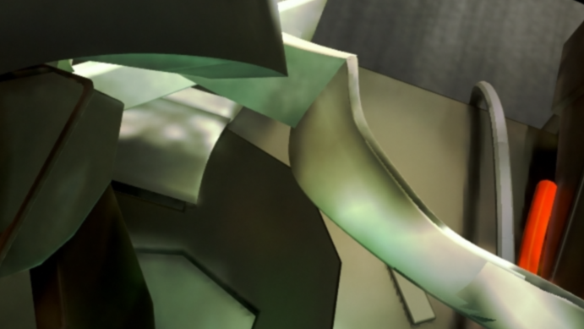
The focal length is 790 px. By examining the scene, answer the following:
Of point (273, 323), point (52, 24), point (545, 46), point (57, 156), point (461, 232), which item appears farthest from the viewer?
point (545, 46)

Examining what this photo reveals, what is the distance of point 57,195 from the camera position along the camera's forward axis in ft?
0.452

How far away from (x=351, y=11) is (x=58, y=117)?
1.299 meters

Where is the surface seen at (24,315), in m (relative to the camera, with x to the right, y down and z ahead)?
(-0.075, 0.043, 0.221)

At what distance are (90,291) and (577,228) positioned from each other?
5.29 inches

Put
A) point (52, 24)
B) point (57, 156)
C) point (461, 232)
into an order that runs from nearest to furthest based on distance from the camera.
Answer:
point (52, 24), point (57, 156), point (461, 232)

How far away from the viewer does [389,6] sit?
4.613ft

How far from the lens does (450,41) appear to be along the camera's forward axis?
138.6 cm

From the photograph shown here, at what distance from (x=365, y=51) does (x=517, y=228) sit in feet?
3.663

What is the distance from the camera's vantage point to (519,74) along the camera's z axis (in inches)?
54.04

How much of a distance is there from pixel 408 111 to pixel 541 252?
0.069 m

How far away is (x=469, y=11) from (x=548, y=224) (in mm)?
1253

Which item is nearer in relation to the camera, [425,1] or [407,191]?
[407,191]

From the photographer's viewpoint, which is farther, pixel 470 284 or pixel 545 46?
pixel 545 46

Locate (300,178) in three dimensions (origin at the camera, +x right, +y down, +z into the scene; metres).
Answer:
(0.002, 0.003, 0.179)

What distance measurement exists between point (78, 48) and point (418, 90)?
0.196 meters

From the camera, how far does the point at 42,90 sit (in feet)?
0.372

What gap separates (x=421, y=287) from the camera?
14.5 cm

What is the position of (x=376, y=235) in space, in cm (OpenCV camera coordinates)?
(1.7, 1.4, 15.5)

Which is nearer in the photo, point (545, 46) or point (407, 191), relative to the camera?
point (407, 191)

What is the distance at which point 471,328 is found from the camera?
238 millimetres

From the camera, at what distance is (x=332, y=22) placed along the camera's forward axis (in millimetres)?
1371

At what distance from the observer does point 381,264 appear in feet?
0.799
